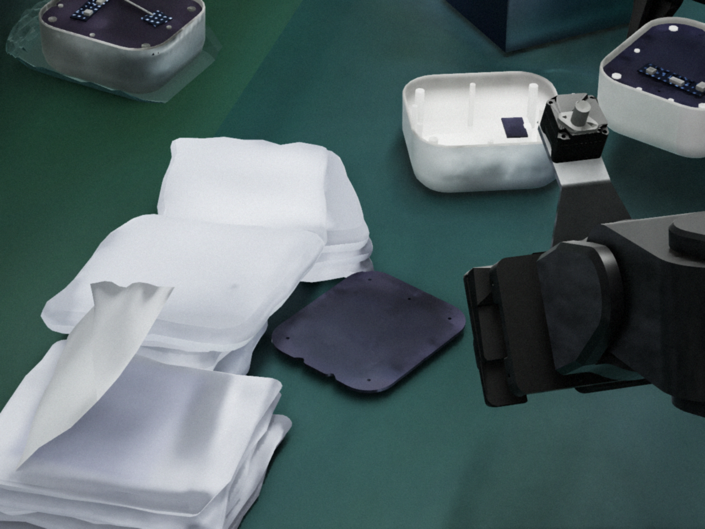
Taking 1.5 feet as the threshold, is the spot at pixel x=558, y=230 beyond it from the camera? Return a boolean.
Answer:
True
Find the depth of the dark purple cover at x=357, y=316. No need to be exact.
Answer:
4 feet.
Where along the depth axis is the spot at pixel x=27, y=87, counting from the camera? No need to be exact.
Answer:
Somewhere near 5 feet.
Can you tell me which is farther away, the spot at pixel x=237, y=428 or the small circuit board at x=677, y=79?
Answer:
The small circuit board at x=677, y=79 lies farther out.
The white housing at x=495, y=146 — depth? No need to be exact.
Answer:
4 feet from the camera.
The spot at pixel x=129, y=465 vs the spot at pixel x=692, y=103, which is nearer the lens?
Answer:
It looks like the spot at pixel x=129, y=465 is nearer.
